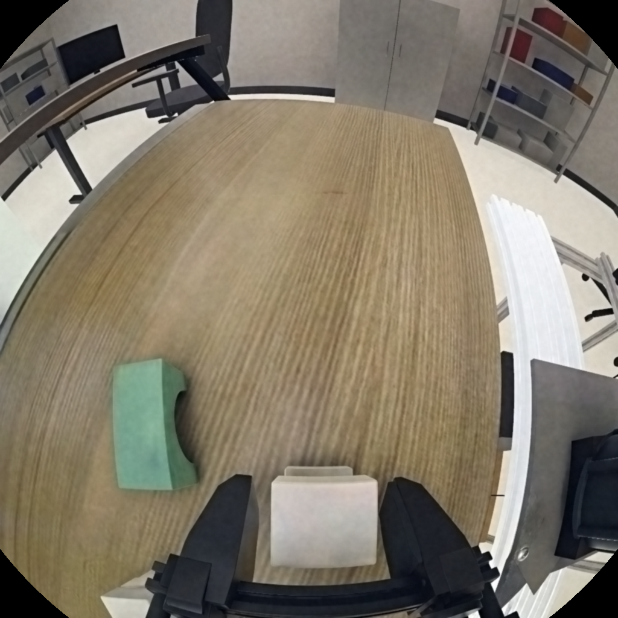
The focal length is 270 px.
Measured from the fingertips in the gripper frame, the green arch block at pixel column 145, row 425 lies 7.7 cm to the left, 1.4 cm up and 1.8 cm forward.
Measured sideways from the fingers, the position of point column 433, row 187 is 11.8 cm to the right.
Along its own axes, the gripper should go toward point column 92, row 469 by 13.6 cm to the left and 3.3 cm down.
The end effector reaches point column 292, row 310 with its fingertips after moving 1.4 cm to the left, 4.8 cm up and 9.2 cm forward.
To face point column 433, row 187 head-on, the arm should shift in its camera frame up.
Ignoring sideways offset, point column 92, row 469 is ahead of the fingertips along the approach axis by 1.6 cm.
The fingertips would draw level with point column 433, row 187 after a forward move of 18.6 cm.
